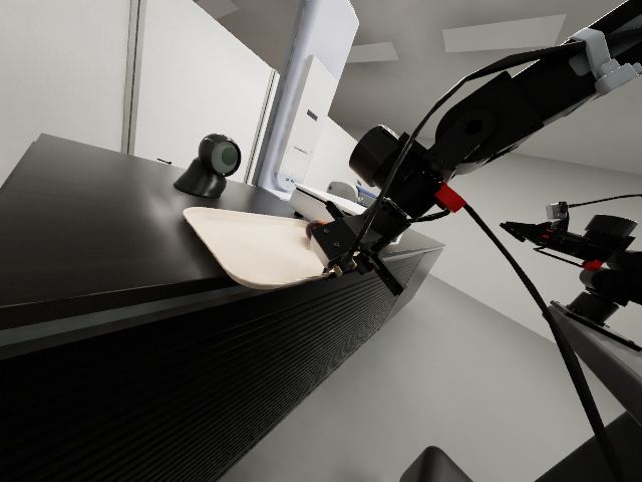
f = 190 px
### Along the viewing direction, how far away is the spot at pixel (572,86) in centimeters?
15.4 cm

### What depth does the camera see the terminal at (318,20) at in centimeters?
72.8 cm

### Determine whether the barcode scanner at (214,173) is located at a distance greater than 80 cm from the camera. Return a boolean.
false

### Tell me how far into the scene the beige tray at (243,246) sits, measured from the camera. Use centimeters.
31.5 cm

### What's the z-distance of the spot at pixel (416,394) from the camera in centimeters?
130.9 cm

